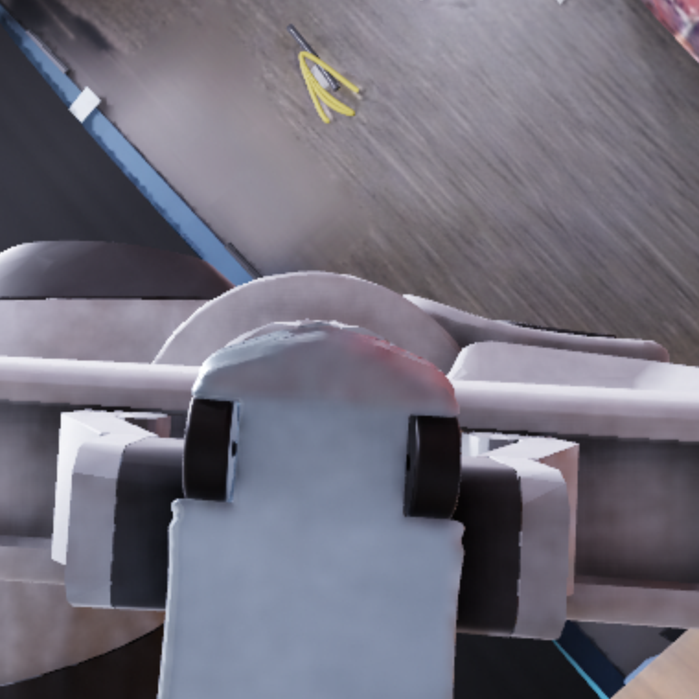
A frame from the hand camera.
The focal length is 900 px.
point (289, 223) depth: 1.879 m
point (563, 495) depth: 0.097 m
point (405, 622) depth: 0.085 m
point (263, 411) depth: 0.085 m
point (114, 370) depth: 0.142 m
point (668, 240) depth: 1.945 m
